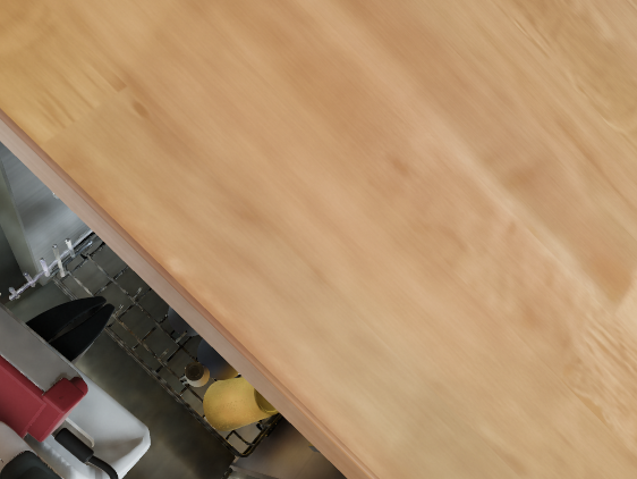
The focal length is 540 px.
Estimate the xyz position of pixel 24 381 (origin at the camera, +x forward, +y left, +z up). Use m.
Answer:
(0.265, 0.148, -0.072)

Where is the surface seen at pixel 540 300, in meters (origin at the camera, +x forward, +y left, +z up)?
(0.263, -0.106, -0.029)

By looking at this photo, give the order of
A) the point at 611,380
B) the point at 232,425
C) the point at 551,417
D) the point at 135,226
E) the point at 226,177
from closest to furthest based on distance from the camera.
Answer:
the point at 135,226
the point at 226,177
the point at 551,417
the point at 611,380
the point at 232,425

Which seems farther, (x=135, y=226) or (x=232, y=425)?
(x=232, y=425)

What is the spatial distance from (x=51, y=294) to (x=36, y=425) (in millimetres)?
559

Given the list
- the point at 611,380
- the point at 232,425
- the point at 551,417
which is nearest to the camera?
the point at 551,417

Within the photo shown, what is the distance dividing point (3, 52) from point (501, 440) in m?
0.253

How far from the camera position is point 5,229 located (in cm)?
72.6

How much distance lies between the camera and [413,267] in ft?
0.793

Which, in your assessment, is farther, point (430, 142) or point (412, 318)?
point (430, 142)

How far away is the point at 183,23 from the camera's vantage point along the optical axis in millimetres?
236

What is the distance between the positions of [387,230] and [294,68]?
0.281 ft

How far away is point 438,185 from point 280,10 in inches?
4.37

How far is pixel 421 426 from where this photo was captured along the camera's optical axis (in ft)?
0.718

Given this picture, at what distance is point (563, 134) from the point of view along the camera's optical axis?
12.09 inches

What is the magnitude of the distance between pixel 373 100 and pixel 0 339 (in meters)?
0.224

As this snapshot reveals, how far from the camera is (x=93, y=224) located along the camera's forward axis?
8.31 inches

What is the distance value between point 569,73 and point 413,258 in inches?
6.67

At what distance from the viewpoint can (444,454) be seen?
0.219 metres

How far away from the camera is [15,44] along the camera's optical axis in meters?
0.204

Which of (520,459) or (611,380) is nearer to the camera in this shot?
(520,459)

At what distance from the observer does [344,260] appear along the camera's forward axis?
9.03 inches

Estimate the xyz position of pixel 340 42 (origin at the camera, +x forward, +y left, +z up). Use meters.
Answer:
(0.266, -0.010, 0.095)
